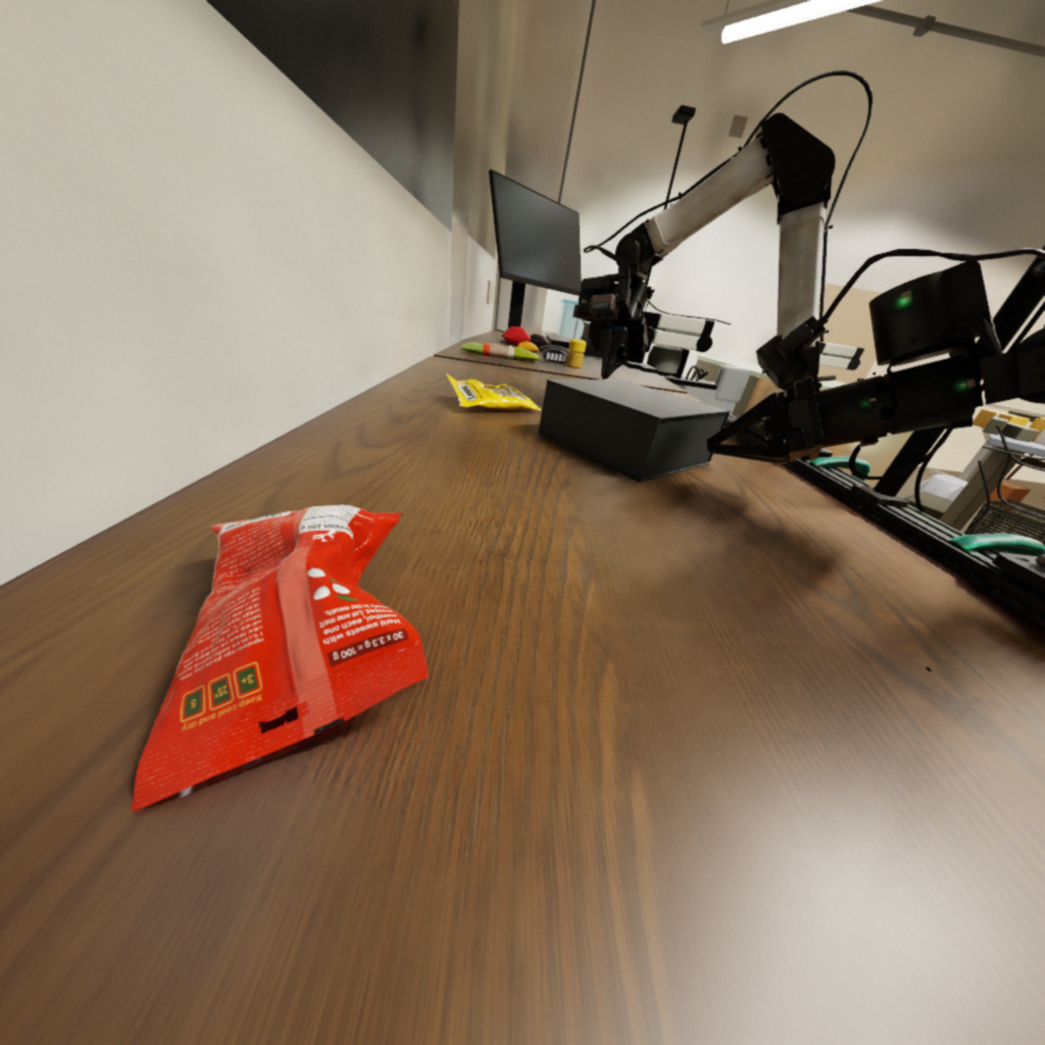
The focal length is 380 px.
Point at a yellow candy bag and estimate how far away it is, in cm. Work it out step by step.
Pixel: (500, 394)
Edge pixels: (454, 389), (536, 405)
Span in pixels = √((536 - 454)² + (405 - 389)²) = 84 px
Actual span ≈ 16.2 cm
Distance = focal length × actual span / span in pixels = 380 × 16.2 / 84 = 73.3 cm
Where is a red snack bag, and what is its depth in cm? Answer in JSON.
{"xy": [285, 590], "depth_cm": 17.4}
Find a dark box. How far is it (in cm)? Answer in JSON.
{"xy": [626, 437], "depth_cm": 48.3}
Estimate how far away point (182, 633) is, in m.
0.203
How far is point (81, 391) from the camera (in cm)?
30.0
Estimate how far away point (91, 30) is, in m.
0.278
